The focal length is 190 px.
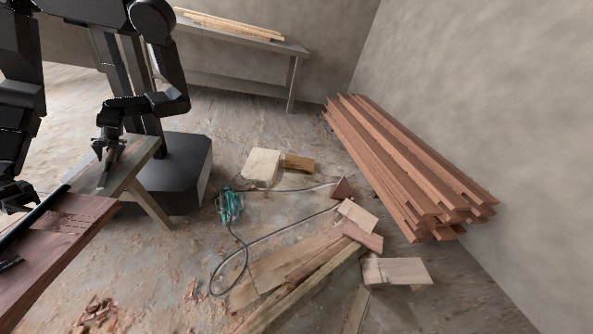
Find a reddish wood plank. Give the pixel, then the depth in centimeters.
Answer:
[44,237], 53.5 centimeters

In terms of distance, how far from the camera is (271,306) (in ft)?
2.929

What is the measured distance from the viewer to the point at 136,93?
3.023ft

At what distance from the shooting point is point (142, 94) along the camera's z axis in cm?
92.8

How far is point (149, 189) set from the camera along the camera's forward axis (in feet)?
3.239

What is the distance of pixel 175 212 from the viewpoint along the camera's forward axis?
111.3 cm

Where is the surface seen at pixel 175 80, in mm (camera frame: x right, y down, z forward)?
(-554, -397, 871)

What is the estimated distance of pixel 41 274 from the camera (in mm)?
473

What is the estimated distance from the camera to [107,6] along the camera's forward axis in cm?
63.5

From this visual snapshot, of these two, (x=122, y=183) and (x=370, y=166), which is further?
(x=370, y=166)

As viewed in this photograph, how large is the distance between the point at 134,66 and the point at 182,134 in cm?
61.2

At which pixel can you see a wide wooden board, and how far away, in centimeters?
(288, 259), 104.8 centimeters

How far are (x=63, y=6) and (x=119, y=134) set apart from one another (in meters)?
0.429

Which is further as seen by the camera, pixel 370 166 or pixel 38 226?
pixel 370 166

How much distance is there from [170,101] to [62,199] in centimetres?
53.3

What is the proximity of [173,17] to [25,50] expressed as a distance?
0.488 m

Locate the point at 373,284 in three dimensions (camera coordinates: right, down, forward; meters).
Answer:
(0.441, 0.668, 1.083)

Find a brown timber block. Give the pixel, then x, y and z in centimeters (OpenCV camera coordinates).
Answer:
[292,163], at (-3.9, -3.0, 177.0)

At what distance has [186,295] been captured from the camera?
0.874 metres

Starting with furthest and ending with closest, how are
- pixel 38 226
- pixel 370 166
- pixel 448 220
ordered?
pixel 370 166 → pixel 448 220 → pixel 38 226

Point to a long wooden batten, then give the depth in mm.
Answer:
(265, 322), 818 mm
